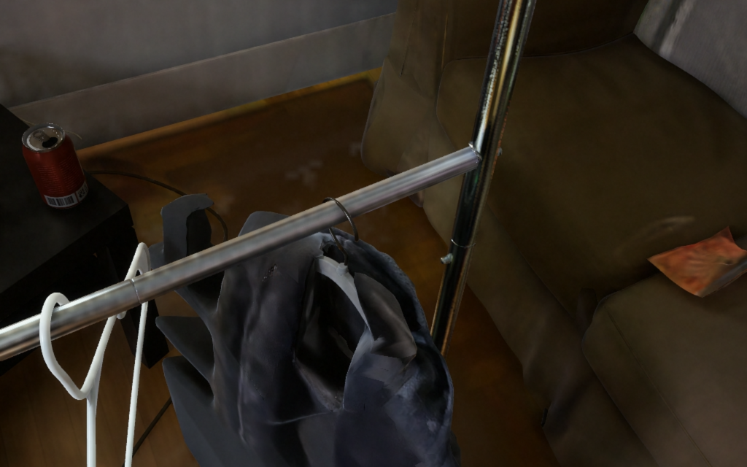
I need the actual distance from the white hangers located at (49,356) to the red soda can located at (68,191), not the on-screen one. In mm, please.
Roughly 635 mm.

Can you estimate how wide the red soda can located at (68,191) actually is, in mm?
Roughly 67 mm.

For this image, determine the depth of the clothes hanging rack located at (489,117). In mm, please.
Roughly 627 mm.

Sanity check: how long is the red soda can located at (68,191) really, in mm?
Roughly 128 mm.

